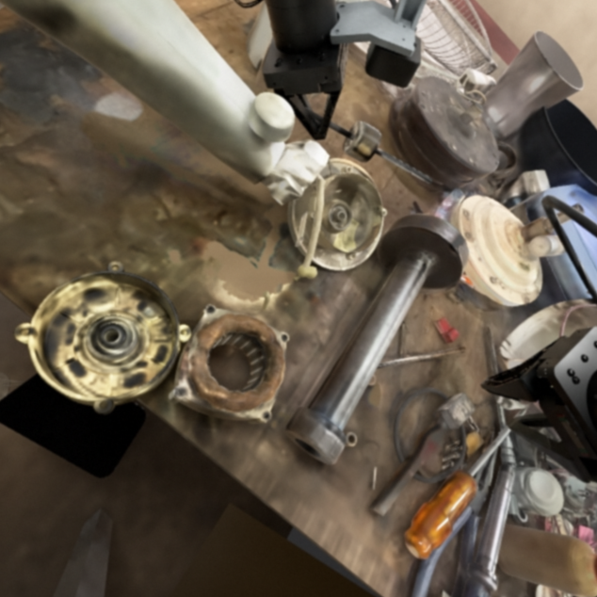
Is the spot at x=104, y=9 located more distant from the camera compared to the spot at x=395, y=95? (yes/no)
no
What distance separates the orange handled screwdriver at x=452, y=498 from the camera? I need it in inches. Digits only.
12.8
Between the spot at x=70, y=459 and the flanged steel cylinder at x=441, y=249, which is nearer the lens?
flanged steel cylinder at x=441, y=249
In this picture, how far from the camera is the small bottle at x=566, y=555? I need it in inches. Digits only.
11.7
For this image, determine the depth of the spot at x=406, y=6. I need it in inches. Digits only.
11.2
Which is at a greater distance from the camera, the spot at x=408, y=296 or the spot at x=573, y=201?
spot at x=573, y=201
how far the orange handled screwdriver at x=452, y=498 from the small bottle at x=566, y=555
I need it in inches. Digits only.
3.8
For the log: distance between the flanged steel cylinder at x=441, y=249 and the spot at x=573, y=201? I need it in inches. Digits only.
13.0
